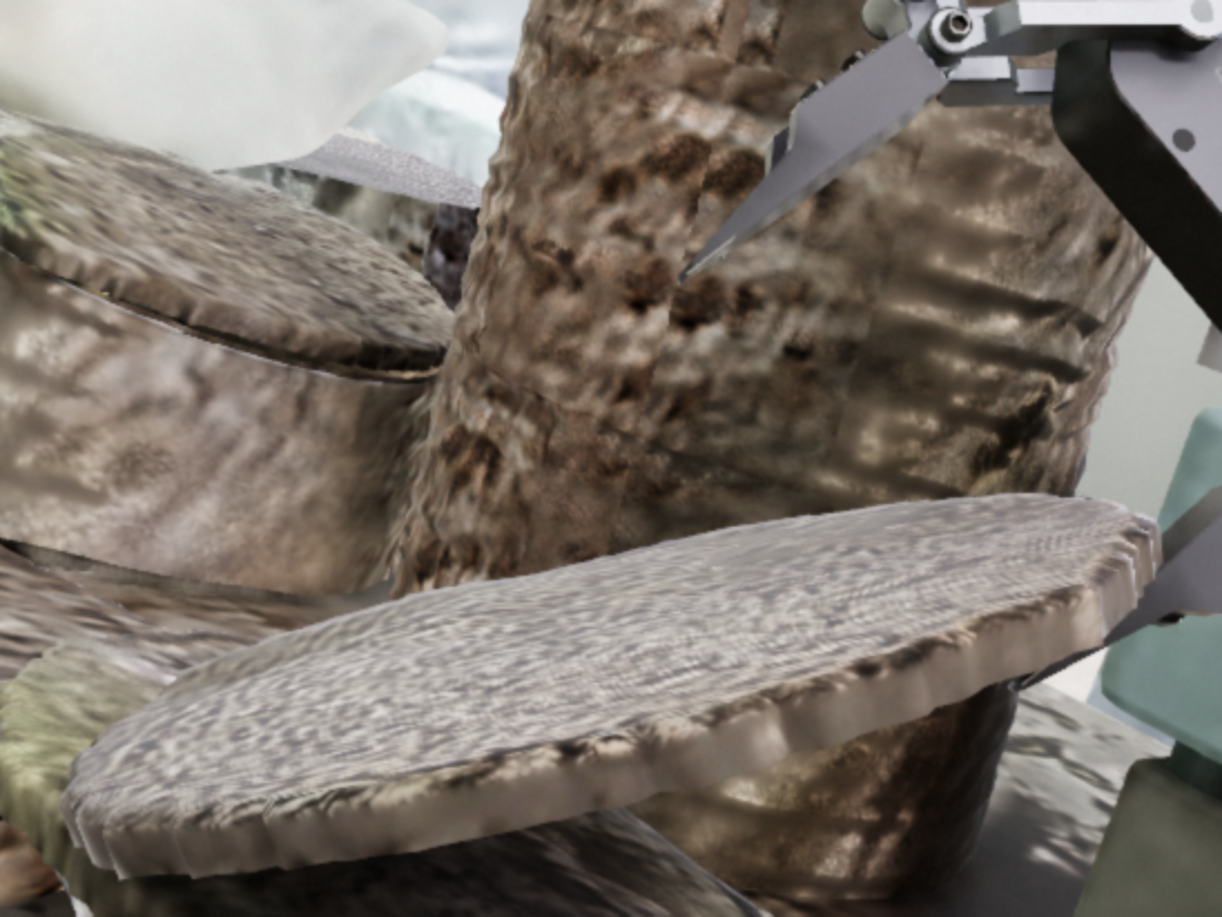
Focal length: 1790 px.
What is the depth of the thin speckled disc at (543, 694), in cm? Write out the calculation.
Real size: about 18.3 cm
Endpoints: (60, 797), (1163, 563)
Apparent size = sqrt((1163 - 60)^2 + (797 - 563)^2) = 1128 px
Distance from the camera = focal length * real size / apparent size = 1790 * 18.3 / 1128 = 29.0 cm
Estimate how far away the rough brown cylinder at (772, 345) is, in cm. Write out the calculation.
Real size: about 18.6 cm
Endpoints: (468, 262), (1090, 433)
Apparent size = sqrt((1090 - 468)^2 + (433 - 262)^2) = 645 px
Distance from the camera = focal length * real size / apparent size = 1790 * 18.6 / 645 = 51.6 cm
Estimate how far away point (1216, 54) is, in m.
0.330
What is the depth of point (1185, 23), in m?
0.323
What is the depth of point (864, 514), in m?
0.407
